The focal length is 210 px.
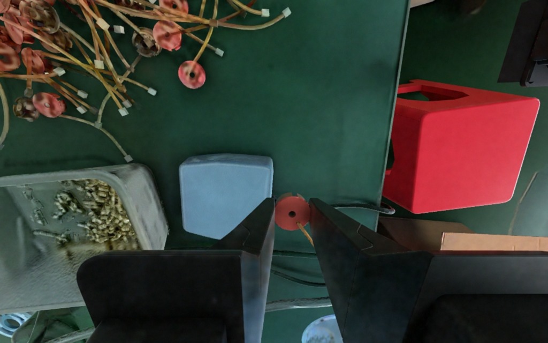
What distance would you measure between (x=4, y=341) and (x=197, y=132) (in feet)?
1.333

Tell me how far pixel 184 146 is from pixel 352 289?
0.184 metres

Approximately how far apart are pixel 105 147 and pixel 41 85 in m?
0.065

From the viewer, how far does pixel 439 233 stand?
0.993m

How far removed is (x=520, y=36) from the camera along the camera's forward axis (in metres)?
0.171

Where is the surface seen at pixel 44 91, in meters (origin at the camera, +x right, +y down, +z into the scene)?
(-0.195, -0.068, 0.181)

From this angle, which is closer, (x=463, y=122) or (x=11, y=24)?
(x=11, y=24)

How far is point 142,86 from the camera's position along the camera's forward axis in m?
0.175

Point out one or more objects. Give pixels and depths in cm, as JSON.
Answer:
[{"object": "red stool", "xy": [478, 159], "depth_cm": 49.4}, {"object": "hose", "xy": [318, 302], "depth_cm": 20.1}]

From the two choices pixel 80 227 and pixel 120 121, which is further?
pixel 80 227

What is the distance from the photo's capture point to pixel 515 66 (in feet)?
0.577

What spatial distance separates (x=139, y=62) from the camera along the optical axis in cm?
17.5

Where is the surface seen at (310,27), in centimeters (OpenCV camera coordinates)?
(2.9, -11.4, 17.0)

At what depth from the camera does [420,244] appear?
89.1cm

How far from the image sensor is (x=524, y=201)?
3.538ft

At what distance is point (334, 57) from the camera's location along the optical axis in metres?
0.178

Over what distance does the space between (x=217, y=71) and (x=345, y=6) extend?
113 millimetres

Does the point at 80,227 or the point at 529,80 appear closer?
the point at 529,80
